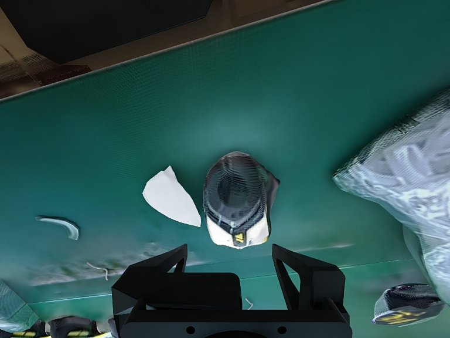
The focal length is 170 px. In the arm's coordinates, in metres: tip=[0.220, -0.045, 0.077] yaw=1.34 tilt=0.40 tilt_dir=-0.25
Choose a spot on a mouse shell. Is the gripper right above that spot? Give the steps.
Mouse shell: pixel (392, 312)
Spot straight below the gripper: (229, 243)
Offset right in the image ≈ 0.235 m
Offset up in the image ≈ -0.137 m
Image right, in the arm's axes = (cos(yaw), sin(yaw)) = (cos(1.34), sin(1.34)) = (0.229, 0.973)
Image up, in the arm's axes = (-sin(yaw), cos(yaw)) = (-0.973, 0.229)
Move = offset right · image right + offset up · image up = 0.235 · (0.229, 0.973) + (-0.137) · (-0.973, 0.229) = (0.187, 0.197) m
New position = tip + move = (0.220, -0.045) + (0.187, 0.197) = (0.407, 0.152) m
Length of the move = √(0.187² + 0.197²) = 0.272 m
Lined up (within 0.02 m)? 0.272 ≥ 0.02, so no
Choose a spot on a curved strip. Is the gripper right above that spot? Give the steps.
Curved strip: pixel (72, 235)
Spot straight below the gripper: (229, 243)
Offset right in the image ≈ -0.196 m
Offset up in the image ≈ -0.016 m, after correcting for the viewing angle (in raw pixels, the point is above the landing spot)
Image right, in the arm's axes = (cos(yaw), sin(yaw)) = (cos(1.34), sin(1.34)) = (0.229, 0.973)
Image up, in the arm's axes = (-sin(yaw), cos(yaw)) = (-0.973, 0.229)
Move = offset right · image right + offset up · image up = -0.196 · (0.229, 0.973) + (-0.016) · (-0.973, 0.229) = (-0.029, -0.194) m
New position = tip + move = (0.220, -0.045) + (-0.029, -0.194) = (0.191, -0.239) m
Length of the move = √((-0.029)² + (-0.194)²) = 0.196 m
Lined up (within 0.02 m)? 0.196 ≥ 0.02, so no
